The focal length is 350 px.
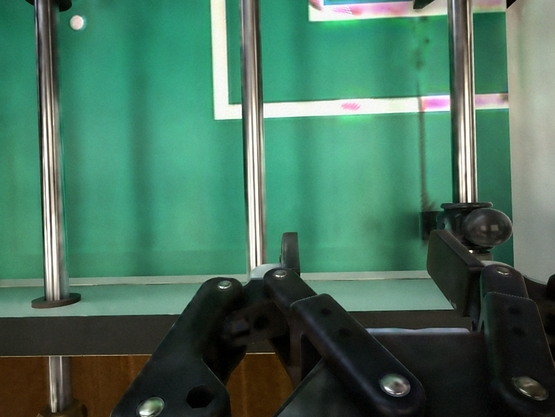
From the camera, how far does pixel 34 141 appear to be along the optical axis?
0.341 metres

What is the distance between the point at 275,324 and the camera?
0.394 ft

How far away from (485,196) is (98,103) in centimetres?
37.1

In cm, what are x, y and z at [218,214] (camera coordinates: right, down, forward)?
(-5.5, 0.5, 33.4)

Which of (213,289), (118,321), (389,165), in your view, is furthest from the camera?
(389,165)

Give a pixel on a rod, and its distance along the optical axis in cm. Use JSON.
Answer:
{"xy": [46, 86], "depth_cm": 25.5}

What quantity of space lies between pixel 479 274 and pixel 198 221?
255mm

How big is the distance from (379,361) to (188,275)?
28.2cm

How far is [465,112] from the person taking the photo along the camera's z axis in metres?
0.243

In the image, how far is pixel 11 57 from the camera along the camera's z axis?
34.1cm

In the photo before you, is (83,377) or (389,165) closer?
(389,165)

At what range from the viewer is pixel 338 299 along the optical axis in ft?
0.815

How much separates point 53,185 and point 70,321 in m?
0.097

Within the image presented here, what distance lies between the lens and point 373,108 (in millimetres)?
327

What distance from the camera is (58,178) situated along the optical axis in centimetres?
25.8

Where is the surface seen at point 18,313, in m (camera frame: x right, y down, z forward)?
(-0.174, 0.070, 0.238)

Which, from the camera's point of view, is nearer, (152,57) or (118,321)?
(118,321)

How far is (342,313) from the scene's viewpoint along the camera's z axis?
0.093 metres
